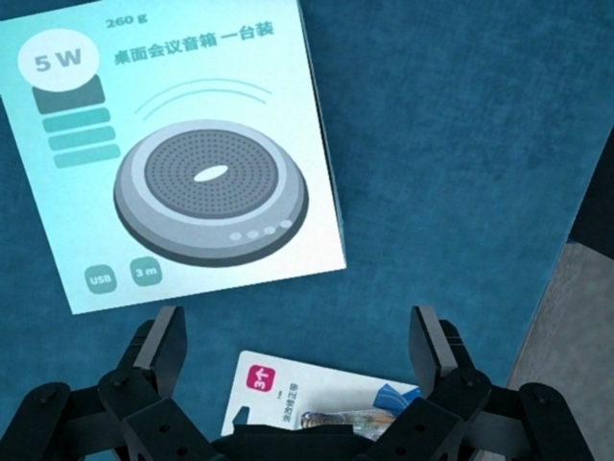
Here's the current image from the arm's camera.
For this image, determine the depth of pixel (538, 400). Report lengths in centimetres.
It's 13.5 cm away.
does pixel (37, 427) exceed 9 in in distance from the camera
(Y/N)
N
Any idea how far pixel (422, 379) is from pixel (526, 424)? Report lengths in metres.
Straight line: 0.042 m.
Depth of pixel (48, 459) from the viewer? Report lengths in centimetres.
I'd say 12.1 cm.
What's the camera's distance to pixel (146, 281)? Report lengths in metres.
It's 0.284 m away.
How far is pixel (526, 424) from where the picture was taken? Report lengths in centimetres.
Around 13.0 cm.
